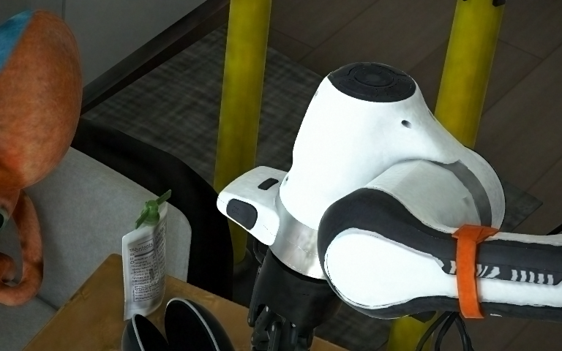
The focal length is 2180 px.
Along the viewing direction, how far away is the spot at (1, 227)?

289 centimeters

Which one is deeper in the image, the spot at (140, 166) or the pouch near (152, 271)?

The spot at (140, 166)

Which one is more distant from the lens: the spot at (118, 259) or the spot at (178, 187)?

The spot at (178, 187)

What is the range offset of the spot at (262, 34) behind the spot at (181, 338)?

118 centimeters

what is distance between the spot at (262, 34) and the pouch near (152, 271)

122 centimeters

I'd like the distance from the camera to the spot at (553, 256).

160 centimeters

